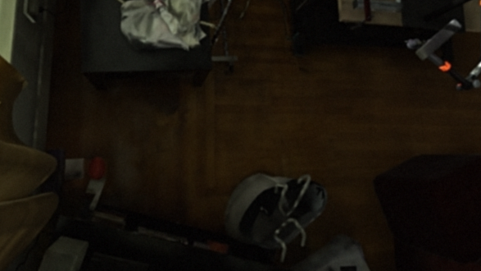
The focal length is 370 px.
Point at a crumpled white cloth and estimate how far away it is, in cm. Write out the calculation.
Position in the image: (155, 14)
Opposite edges: (121, 10), (199, 10)
Apparent size = 199 - 121 = 78 px
Actual size ≈ 33.9 cm
Distance from the camera = focal length × actual size / apparent size = 370 × 33.9 / 78 = 160.8 cm
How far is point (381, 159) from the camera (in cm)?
239.8
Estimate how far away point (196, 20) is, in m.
1.687
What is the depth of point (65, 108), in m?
1.922
